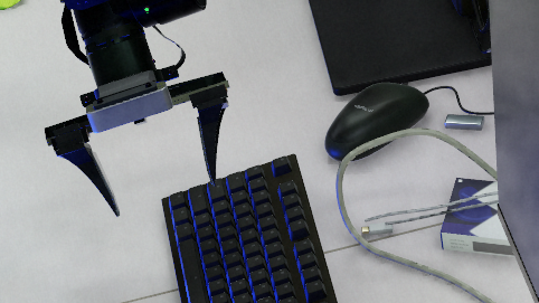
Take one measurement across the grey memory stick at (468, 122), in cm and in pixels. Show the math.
Real span ≈ 3.7 cm
Endpoints: (445, 121), (483, 123)
Apparent span = √((483 − 445)² + (123 − 121)²) = 38 px
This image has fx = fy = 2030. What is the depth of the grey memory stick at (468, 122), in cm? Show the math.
Depth = focal length × real span / apparent span = 2030 × 3.7 / 38 = 197.7 cm
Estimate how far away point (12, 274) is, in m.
1.90
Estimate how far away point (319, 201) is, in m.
1.90
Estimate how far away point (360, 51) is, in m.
2.04
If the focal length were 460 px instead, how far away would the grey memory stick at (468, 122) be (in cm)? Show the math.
Depth = focal length × real span / apparent span = 460 × 3.7 / 38 = 44.8 cm
